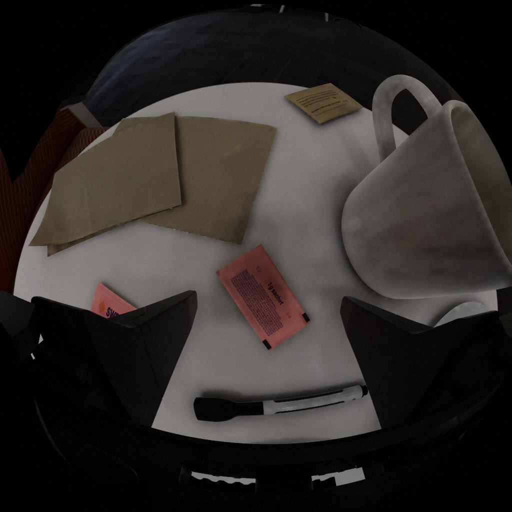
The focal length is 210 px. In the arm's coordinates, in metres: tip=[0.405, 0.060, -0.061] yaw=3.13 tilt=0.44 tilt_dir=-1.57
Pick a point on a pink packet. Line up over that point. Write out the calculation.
Pink packet: at (274, 311)
Going straight down, the gripper lands at: (268, 302)
Offset right in the picture ≈ 0.004 m
Offset up in the picture ≈ -0.006 m
Picture right, in the arm's axes = (cos(yaw), sin(yaw)) = (cos(3.13), sin(3.13)) = (-1.000, 0.012)
Picture up, in the arm's axes = (-sin(yaw), cos(yaw)) = (-0.012, -1.000)
Move = offset right × picture right + offset up × picture up = 0.004 × (-1.000, 0.012) + (-0.006) × (-0.012, -1.000) = (-0.004, 0.006) m
Target = tip + move = (0.405, 0.060) + (-0.004, 0.006) = (0.401, 0.066) m
Distance to move = √((-0.004)² + 0.006²) = 0.007 m
Lined up before the move (within 0.02 m)? 0.007 < 0.02, so yes
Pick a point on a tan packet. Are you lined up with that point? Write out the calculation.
Tan packet: at (320, 98)
Going straight down, the gripper lands at: (268, 302)
Offset right in the picture ≈ 0.045 m
Offset up in the picture ≈ 0.186 m
Picture right, in the arm's axes = (cos(yaw), sin(yaw)) = (cos(3.13), sin(3.13)) = (-1.000, 0.012)
Picture up, in the arm's axes = (-sin(yaw), cos(yaw)) = (-0.012, -1.000)
Move = offset right × picture right + offset up × picture up = 0.045 × (-1.000, 0.012) + 0.186 × (-0.012, -1.000) = (-0.047, -0.185) m
Target = tip + move = (0.405, 0.060) + (-0.047, -0.185) = (0.358, -0.125) m
Distance to move = √((-0.047)² + (-0.185)²) = 0.191 m
Lined up (within 0.02 m)? 0.191 ≥ 0.02, so no
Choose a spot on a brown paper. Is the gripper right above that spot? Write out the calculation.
Brown paper: at (229, 184)
Going straight down, the gripper lands at: (268, 302)
Offset right in the picture ≈ -0.031 m
Offset up in the picture ≈ 0.082 m
Picture right, in the arm's axes = (cos(yaw), sin(yaw)) = (cos(3.13), sin(3.13)) = (-1.000, 0.012)
Picture up, in the arm's axes = (-sin(yaw), cos(yaw)) = (-0.012, -1.000)
Move = offset right × picture right + offset up × picture up = -0.031 × (-1.000, 0.012) + 0.082 × (-0.012, -1.000) = (0.030, -0.082) m
Target = tip + move = (0.405, 0.060) + (0.030, -0.082) = (0.435, -0.022) m
Distance to move = √(0.030² + (-0.082)²) = 0.087 m
Lined up (within 0.02 m)? 0.087 ≥ 0.02, so no
